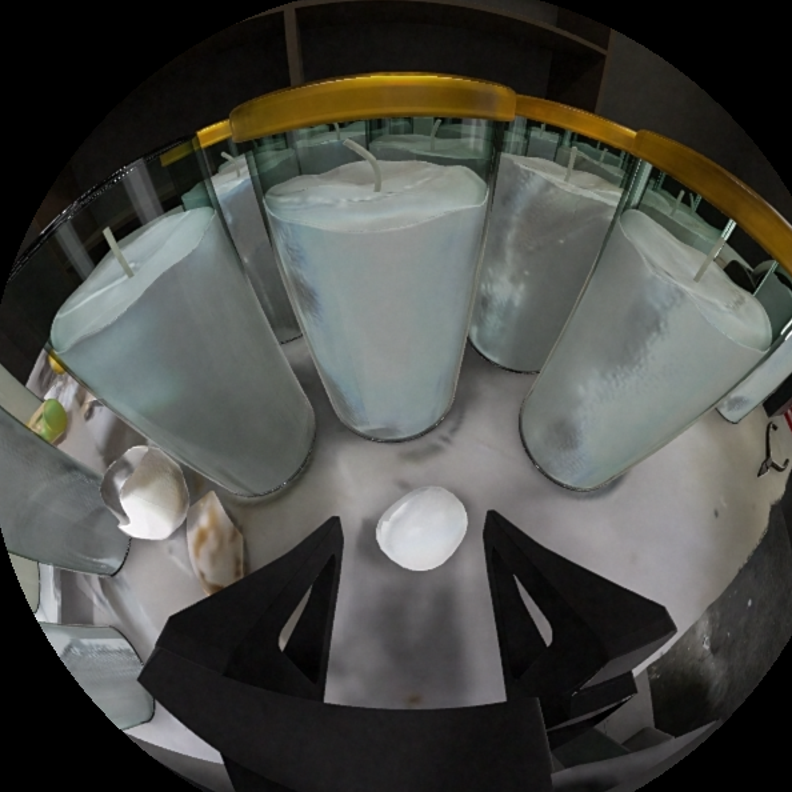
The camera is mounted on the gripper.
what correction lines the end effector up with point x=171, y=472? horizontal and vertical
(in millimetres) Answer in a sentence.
That's 118 mm to the left and 14 mm up.
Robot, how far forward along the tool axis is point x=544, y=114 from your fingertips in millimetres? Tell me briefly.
Looks like 6 mm.
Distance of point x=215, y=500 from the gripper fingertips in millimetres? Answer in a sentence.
The gap is 106 mm.
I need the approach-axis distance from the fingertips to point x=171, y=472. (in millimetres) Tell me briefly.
Still 7 mm.
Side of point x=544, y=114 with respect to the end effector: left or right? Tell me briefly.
From what I can see, right.
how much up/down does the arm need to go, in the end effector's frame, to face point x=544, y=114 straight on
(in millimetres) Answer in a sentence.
I'd say 152 mm up.
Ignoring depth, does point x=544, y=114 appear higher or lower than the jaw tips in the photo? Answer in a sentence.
Point x=544, y=114 is higher in the photo.
